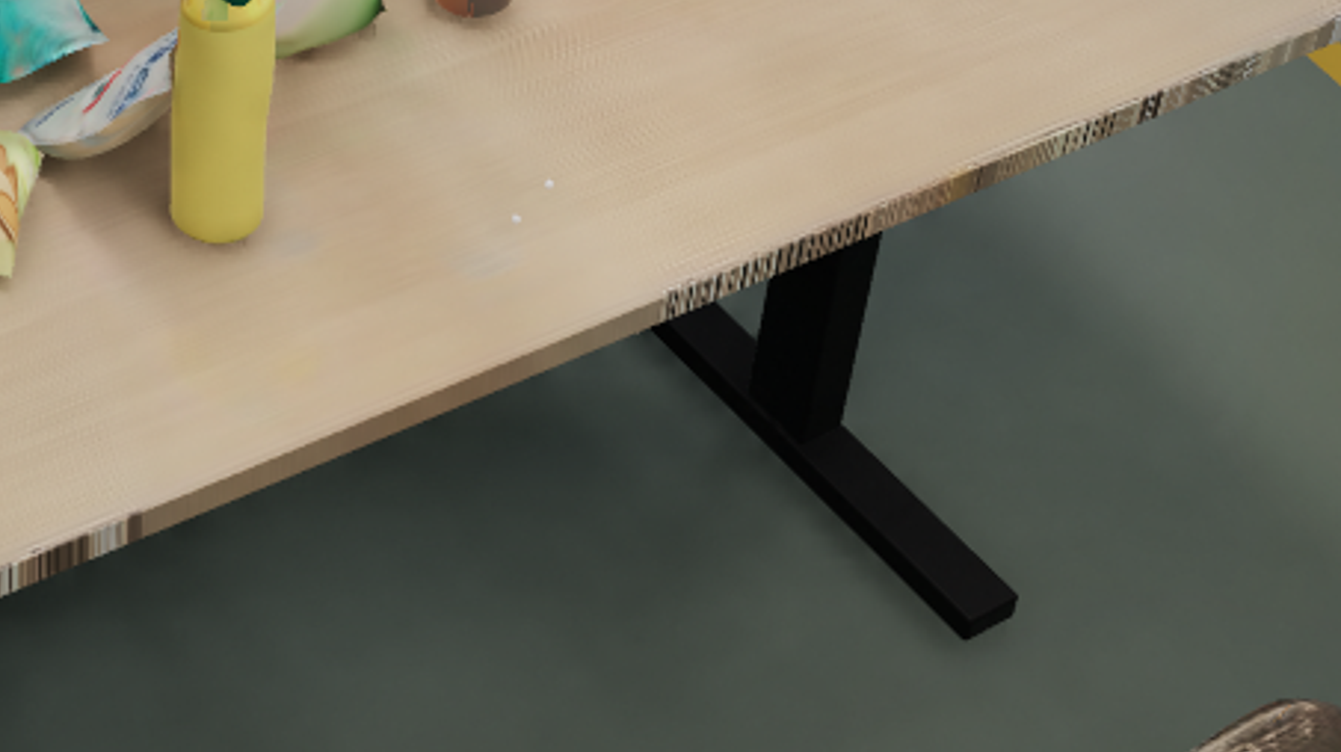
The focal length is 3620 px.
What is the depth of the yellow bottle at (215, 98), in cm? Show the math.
Real span ≈ 6.2 cm
Edges: (172, 95), (268, 102)
Span in pixels = √((268 − 172)² + (102 − 95)²) = 96 px
Depth = focal length × real span ÷ span in pixels = 3620 × 6.2 ÷ 96 = 233.8 cm
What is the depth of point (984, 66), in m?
2.595
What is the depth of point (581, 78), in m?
2.549
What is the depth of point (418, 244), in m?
2.412
